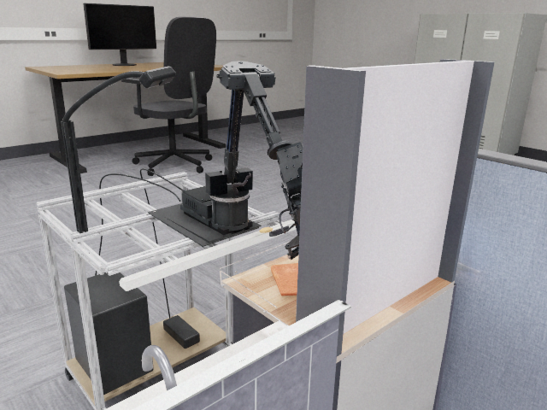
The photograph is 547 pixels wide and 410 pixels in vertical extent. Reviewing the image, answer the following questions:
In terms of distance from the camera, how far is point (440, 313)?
90.3 cm

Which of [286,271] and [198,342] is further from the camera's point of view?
[198,342]

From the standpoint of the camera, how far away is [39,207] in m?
1.246

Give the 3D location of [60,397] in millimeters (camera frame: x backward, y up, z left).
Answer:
(-1397, -582, 644)

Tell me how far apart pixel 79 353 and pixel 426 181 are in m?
1.123

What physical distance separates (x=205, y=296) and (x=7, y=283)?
0.874 meters

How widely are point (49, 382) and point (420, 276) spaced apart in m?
1.218

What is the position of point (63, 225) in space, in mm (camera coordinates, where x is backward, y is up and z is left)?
(-1156, -52, 525)

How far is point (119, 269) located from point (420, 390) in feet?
2.183

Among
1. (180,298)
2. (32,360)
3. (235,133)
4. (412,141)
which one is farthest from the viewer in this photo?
(180,298)

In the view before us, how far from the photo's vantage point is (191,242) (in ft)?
3.424

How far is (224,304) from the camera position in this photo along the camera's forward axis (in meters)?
1.882

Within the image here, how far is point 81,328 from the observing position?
1.287 meters

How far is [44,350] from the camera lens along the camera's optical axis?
1.596 metres

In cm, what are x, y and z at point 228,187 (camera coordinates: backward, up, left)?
(-110.0, 4.2, 10.7)

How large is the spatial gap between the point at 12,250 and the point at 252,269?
6.067 feet

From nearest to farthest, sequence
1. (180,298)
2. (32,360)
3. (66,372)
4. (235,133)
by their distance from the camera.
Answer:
(235,133), (66,372), (32,360), (180,298)

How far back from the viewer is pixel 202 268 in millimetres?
2158

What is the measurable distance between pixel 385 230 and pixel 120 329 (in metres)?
0.851

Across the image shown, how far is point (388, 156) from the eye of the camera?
0.683 m

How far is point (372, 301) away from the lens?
771 mm

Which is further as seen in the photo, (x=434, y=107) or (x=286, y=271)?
(x=286, y=271)

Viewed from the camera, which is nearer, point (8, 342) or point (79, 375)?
point (79, 375)
